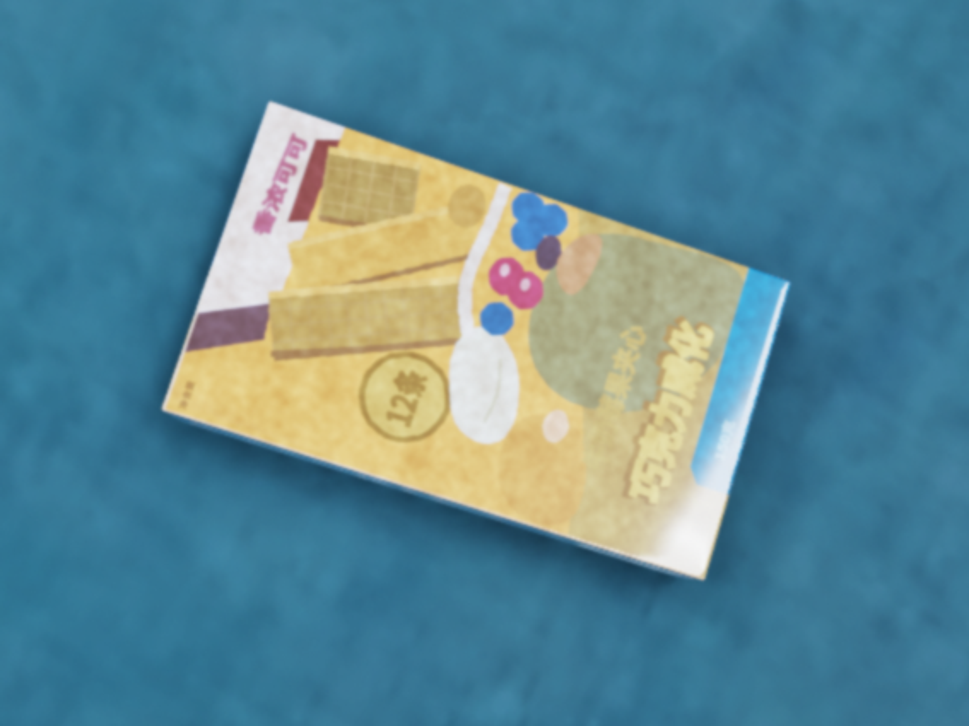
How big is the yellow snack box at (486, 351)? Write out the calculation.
Actual size ≈ 15.1 cm
Edges: (213, 257), (744, 440)
Size in pixels = √((744 − 213)² + (440 − 257)²) = 562 px
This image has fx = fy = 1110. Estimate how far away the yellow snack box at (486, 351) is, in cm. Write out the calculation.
Distance = focal length × actual size ÷ size in pixels = 1110 × 15.1 ÷ 562 = 29.8 cm
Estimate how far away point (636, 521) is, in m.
0.302
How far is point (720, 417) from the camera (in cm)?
30.8
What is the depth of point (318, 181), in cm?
29.7
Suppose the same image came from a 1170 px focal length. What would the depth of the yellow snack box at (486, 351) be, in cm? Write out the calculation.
Distance = focal length × actual size ÷ size in pixels = 1170 × 15.1 ÷ 562 = 31.4 cm
